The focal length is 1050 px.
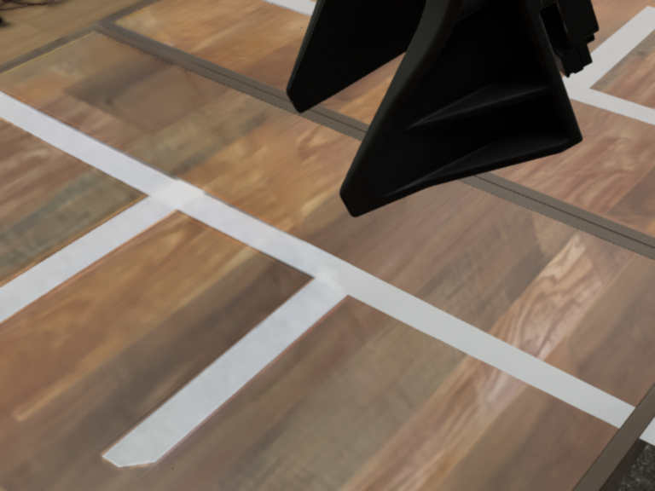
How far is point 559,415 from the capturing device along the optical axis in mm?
576

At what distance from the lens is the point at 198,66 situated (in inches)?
34.89

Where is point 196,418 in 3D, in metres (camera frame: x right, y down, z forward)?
(-0.071, 0.093, 0.569)

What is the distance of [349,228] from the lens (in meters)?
0.710

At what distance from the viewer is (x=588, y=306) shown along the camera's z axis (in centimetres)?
65.0

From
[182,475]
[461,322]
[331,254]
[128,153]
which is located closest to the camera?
[182,475]

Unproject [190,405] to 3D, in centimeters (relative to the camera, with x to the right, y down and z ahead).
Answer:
(-7.5, 8.7, 57.7)

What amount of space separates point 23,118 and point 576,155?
42.3cm

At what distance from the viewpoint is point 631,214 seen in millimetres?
729

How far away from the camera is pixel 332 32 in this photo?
0.406m

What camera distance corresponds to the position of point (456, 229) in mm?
711

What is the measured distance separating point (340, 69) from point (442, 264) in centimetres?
28.5

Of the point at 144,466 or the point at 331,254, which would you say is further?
the point at 331,254

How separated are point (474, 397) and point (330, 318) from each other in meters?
0.103

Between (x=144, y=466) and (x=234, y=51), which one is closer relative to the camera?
(x=144, y=466)

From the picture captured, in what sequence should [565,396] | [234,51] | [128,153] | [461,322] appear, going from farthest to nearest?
[234,51], [128,153], [461,322], [565,396]

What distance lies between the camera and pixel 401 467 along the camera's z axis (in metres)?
0.545

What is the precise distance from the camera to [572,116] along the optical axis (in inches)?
13.16

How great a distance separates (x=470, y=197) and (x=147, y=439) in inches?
11.88

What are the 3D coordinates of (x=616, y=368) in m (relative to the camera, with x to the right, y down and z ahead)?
(0.166, 0.071, 0.606)

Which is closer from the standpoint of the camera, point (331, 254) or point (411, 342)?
point (411, 342)

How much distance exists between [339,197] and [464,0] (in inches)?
17.10

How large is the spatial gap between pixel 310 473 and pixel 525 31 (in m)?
0.293
